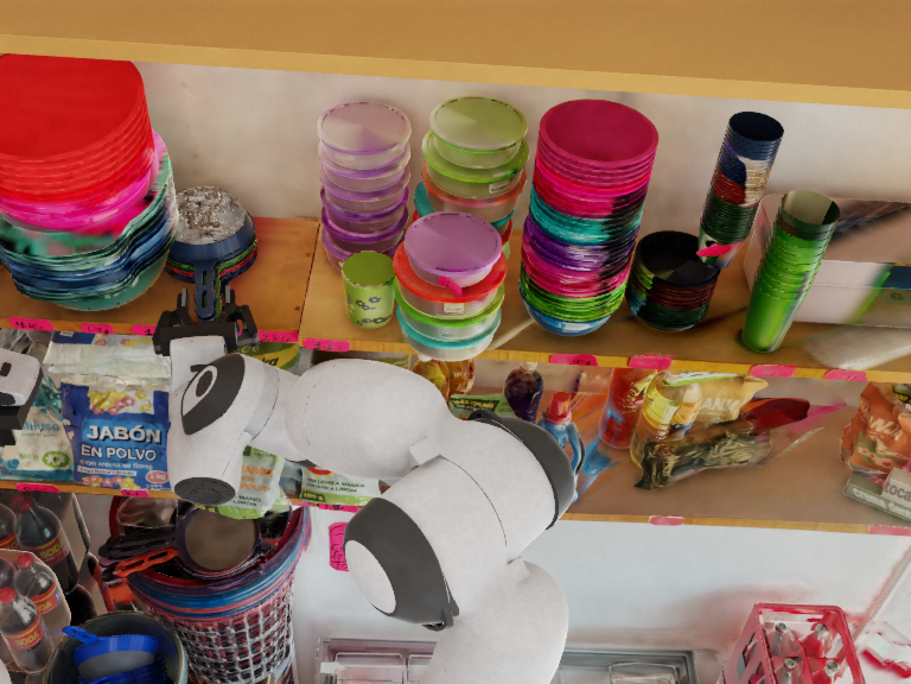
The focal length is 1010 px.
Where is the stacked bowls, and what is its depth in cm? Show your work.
Pixel: (583, 203)
Edges: (555, 333), (606, 100)
Apparent size = √((606 − 555)² + (333 − 100)²) = 239 px
True size ≈ 32.4 cm
Distance from the camera = focal length × true size / apparent size = 1010 × 32.4 / 239 = 136.9 cm
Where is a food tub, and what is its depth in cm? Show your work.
Pixel: (465, 135)
Edges: (431, 131), (526, 131)
Apparent size = 526 − 431 = 95 px
True size ≈ 12.8 cm
Distance from the camera = focal length × true size / apparent size = 1010 × 12.8 / 95 = 136.1 cm
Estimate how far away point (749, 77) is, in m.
1.145
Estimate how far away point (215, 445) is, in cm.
112.4
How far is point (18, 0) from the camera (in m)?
1.183
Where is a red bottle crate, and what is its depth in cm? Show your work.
Pixel: (763, 657)
Edges: (735, 643), (853, 643)
Apparent size = 853 − 735 = 118 px
True size ≈ 27.6 cm
Distance from the camera = focal length × true size / apparent size = 1010 × 27.6 / 118 = 236.2 cm
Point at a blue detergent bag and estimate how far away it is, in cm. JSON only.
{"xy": [121, 412], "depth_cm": 157.1}
